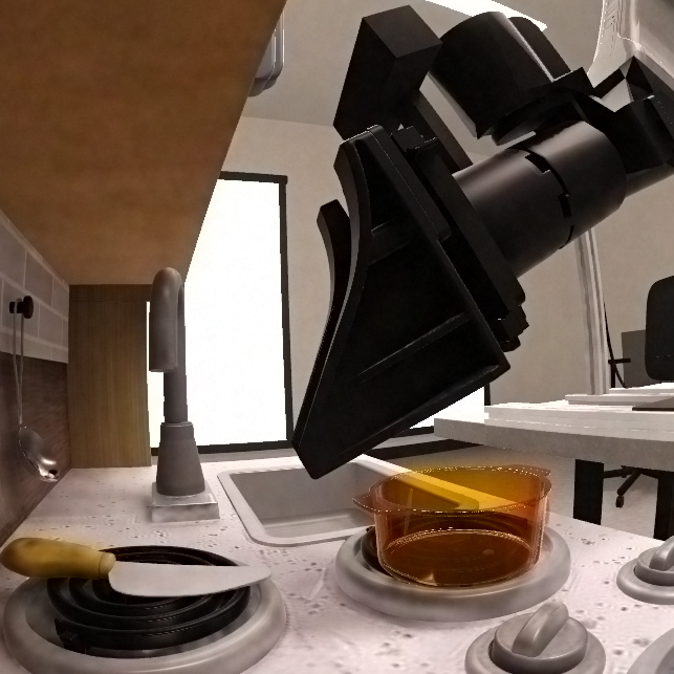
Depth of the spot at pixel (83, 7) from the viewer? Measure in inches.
approx. 4.4 in
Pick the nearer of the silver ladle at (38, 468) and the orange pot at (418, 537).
the orange pot
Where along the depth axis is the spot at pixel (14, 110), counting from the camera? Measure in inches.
approx. 6.3 in
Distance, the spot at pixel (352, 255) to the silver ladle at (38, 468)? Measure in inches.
approx. 11.6 in
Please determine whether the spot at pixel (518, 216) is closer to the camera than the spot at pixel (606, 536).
yes
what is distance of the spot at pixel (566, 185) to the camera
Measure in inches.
approx. 7.5 in
